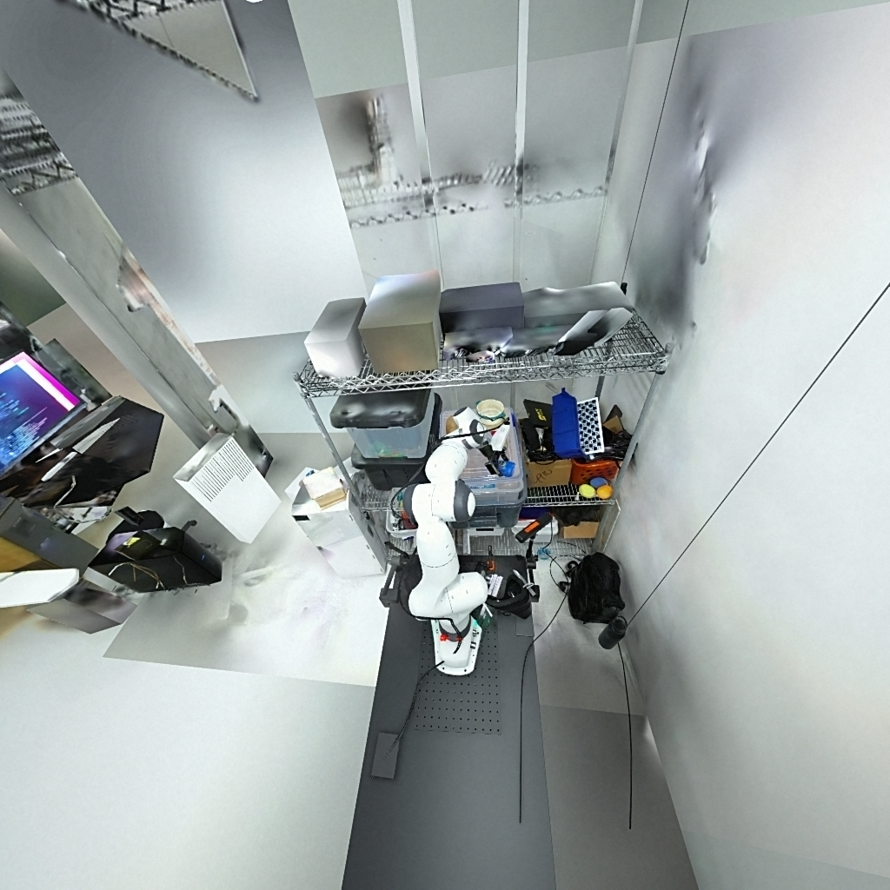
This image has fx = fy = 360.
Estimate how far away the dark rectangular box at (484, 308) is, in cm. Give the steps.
Physical size ≈ 32.4 cm
Opposite edges: (438, 315), (524, 303)
Size in pixels = √((524 − 438)² + (315 − 303)²) = 87 px
Depth = focal length × physical size ÷ size in pixels = 360 × 32.4 ÷ 87 = 134.1 cm
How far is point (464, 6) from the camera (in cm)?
138.4
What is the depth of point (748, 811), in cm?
106.3
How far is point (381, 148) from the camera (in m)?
1.697
